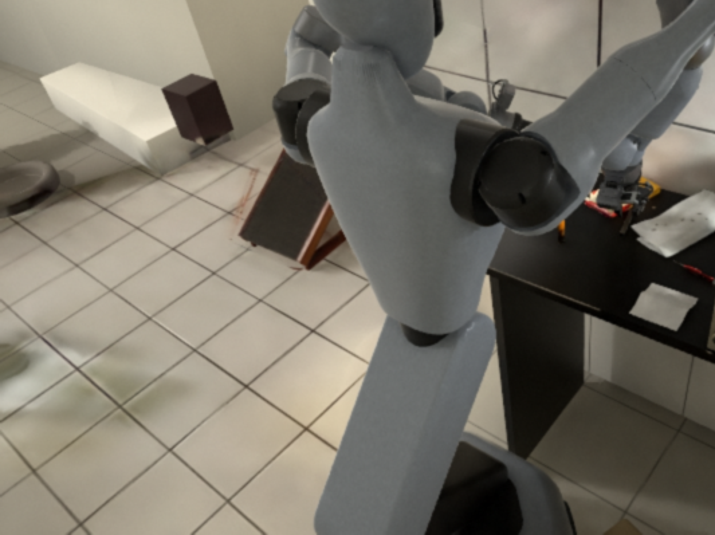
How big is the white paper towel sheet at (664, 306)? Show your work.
Actual span ≈ 8.7 cm
Edge pixels: (638, 296), (685, 314)
Span in pixels = √((685 − 638)² + (314 − 296)²) = 50 px
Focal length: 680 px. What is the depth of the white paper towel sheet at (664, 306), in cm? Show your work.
Depth = focal length × actual span ÷ span in pixels = 680 × 8.7 ÷ 50 = 118.3 cm
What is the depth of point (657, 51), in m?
0.829
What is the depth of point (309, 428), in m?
2.136
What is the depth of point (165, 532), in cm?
192.4
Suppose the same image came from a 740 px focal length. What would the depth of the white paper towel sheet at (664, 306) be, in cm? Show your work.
Depth = focal length × actual span ÷ span in pixels = 740 × 8.7 ÷ 50 = 128.8 cm
